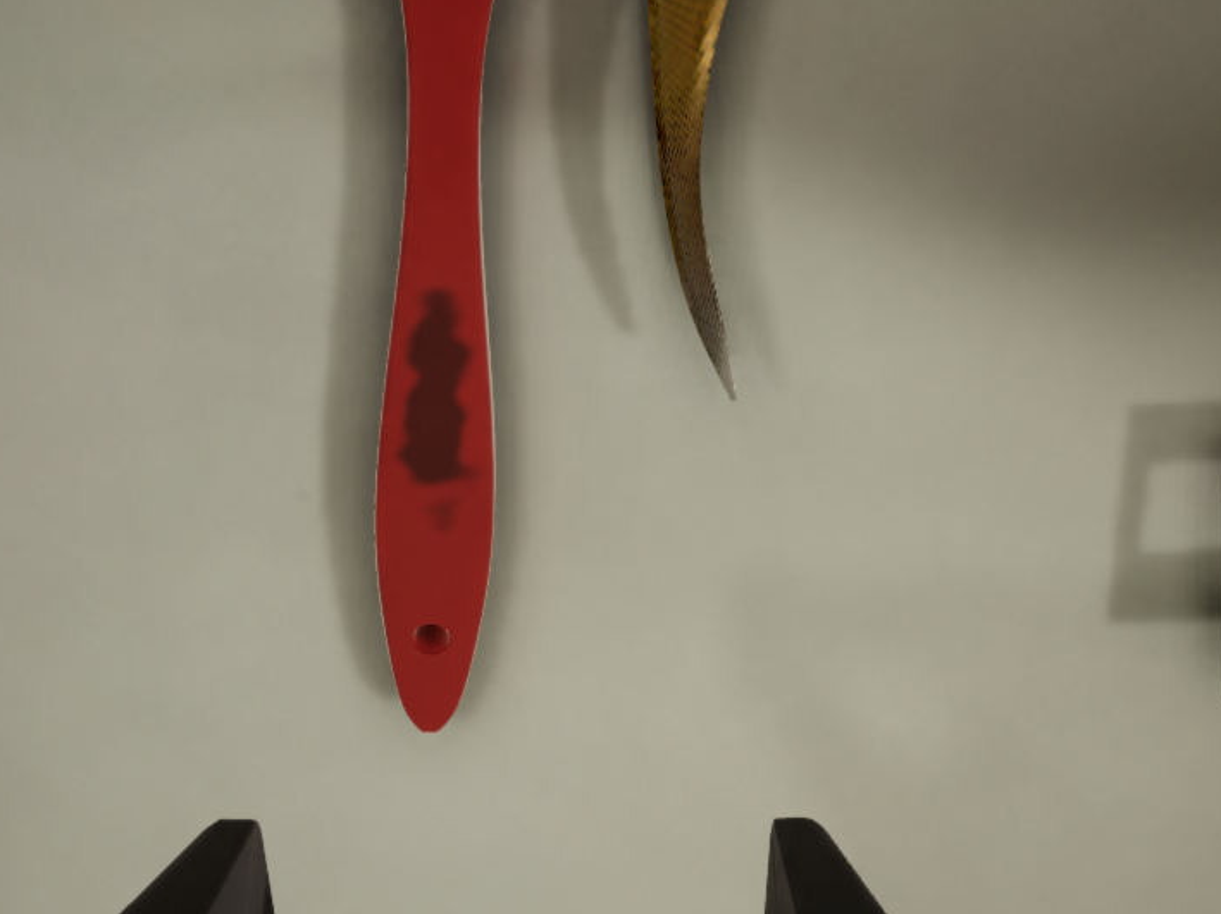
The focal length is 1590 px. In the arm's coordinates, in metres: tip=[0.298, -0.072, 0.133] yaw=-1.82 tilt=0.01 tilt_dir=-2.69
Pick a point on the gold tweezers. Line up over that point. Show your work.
Gold tweezers: at (693, 2)
Spot straight below the gripper: (544, 401)
Offset right in the image ≈ 0.013 m
Offset up in the image ≈ 0.045 m
Image right, in the arm's axes = (cos(yaw), sin(yaw)) = (cos(-1.82), sin(-1.82)) = (-0.247, -0.969)
Image up, in the arm's axes = (-sin(yaw), cos(yaw)) = (0.969, -0.247)
Move = offset right × image right + offset up × image up = 0.013 × (-0.247, -0.969) + 0.045 × (0.969, -0.247) = (0.040, -0.024) m
Goal = tip + move = (0.298, -0.072) + (0.040, -0.024) = (0.338, -0.096) m
Distance to move = √(0.040² + (-0.024)²) = 0.047 m
Lined up before the move (within 0.02 m)? 0.047 ≥ 0.02, so no
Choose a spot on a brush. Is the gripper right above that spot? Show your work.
Brush: at (438, 264)
Spot straight below the gripper: (544, 401)
Offset right in the image ≈ -0.010 m
Offset up in the image ≈ 0.019 m
Image right, in the arm's axes = (cos(yaw), sin(yaw)) = (cos(-1.82), sin(-1.82)) = (-0.247, -0.969)
Image up, in the arm's axes = (-sin(yaw), cos(yaw)) = (0.969, -0.247)
Move = offset right × image right + offset up × image up = -0.010 × (-0.247, -0.969) + 0.019 × (0.969, -0.247) = (0.021, 0.005) m
Goal = tip + move = (0.298, -0.072) + (0.021, 0.005) = (0.319, -0.067) m
Distance to move = √(0.021² + 0.005²) = 0.022 m
Lined up (within 0.02 m)? 0.022 ≥ 0.02, so no
